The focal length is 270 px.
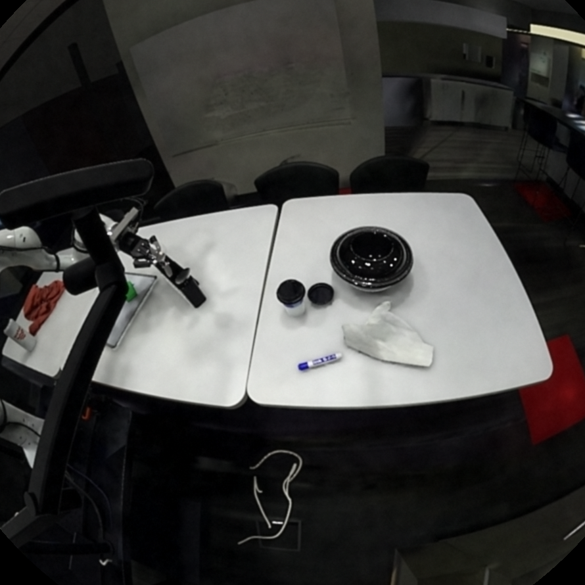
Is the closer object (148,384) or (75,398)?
(75,398)

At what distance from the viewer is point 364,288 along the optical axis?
29.72 inches

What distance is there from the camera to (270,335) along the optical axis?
77.4 centimetres

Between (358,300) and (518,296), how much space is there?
22.39 inches

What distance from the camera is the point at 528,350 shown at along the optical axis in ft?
1.835

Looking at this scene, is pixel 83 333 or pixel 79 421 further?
pixel 79 421

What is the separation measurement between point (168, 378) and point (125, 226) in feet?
1.606

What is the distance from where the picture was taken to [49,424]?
13.7 centimetres

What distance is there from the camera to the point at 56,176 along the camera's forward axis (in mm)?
161

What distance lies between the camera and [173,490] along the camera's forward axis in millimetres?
1057

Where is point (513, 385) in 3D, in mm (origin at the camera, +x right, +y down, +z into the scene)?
(593, 262, 519)

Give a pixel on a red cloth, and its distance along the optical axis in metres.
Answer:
(38, 313), 1.082 metres

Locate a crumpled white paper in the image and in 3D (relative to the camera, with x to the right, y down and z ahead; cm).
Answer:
[380, 334], at (23.2, 11.2, 67.6)

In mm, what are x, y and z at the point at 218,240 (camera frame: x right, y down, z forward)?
(-320, -221, 1107)

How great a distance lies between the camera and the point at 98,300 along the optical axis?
0.219 meters

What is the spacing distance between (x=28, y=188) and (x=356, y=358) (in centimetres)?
72.6

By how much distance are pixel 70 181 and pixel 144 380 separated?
0.738m

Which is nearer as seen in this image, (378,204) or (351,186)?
(378,204)

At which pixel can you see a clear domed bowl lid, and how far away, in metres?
(355, 263), 0.725 metres

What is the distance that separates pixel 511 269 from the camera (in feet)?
2.406
